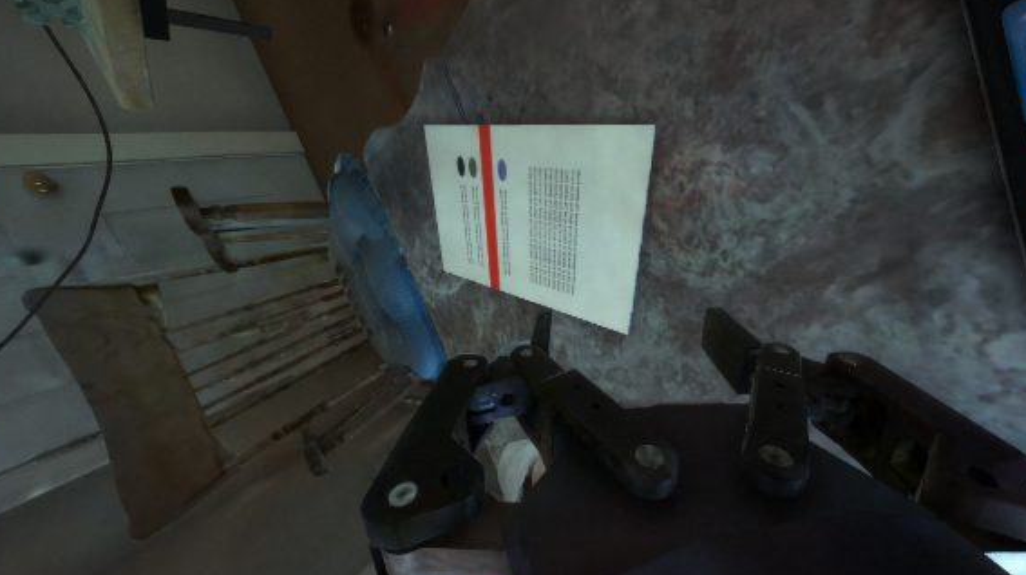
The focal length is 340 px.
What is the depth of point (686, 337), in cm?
25.0
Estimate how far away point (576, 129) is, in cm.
24.1
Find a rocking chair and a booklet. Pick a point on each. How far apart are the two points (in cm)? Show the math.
Rocking chair: at (187, 454), depth ≈ 70.3 cm
Booklet: at (576, 212), depth ≈ 26.3 cm
Difference in the image plane ≈ 87.8 cm
Depth difference = 70.3 − 26.3 = 44.0 cm
Straight-line distance = √(difference in the image plane² + depth difference²) = √(87.8² + 44.0²) = 98.2 cm
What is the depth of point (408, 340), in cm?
66.1
